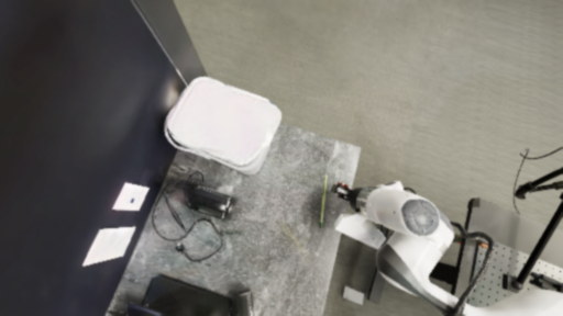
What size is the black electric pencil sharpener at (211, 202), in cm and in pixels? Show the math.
True size: about 12.8 cm
Opposite edges: (192, 196), (234, 209)
Size in pixels = sqrt((234 - 192)^2 + (209 - 196)^2) = 44 px
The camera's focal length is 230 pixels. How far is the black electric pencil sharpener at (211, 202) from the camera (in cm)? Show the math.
Depth = focal length * true size / size in pixels = 230 * 12.8 / 44 = 66.9 cm
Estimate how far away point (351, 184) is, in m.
0.815
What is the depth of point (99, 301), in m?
0.645
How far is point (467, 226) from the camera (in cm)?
86.5
